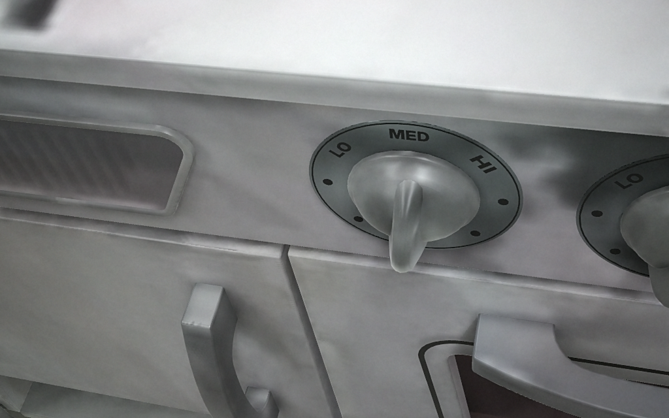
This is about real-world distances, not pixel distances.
distance from the point at (564, 253) to the point at (561, 164) is roughly 42 millimeters
Judging by eye, the toy oven knob at (437, 195) is 218 millimeters from the camera.
The point at (42, 338) appears at a camera distance of 402 millimeters.
Taking depth into account, the point at (296, 141) and the toy oven knob at (437, 195) are 41 millimeters apart.
The distance separating the point at (355, 358) and the point at (580, 391) is roughly 102 millimeters.
Looking through the camera, the point at (580, 391) is about 261 millimeters away.
The direct distance between the point at (652, 368) and the point at (42, 338) works out to 277 millimeters.
Looking at the point at (561, 164) and the point at (652, 368), what sits nearer the lens is the point at (561, 164).
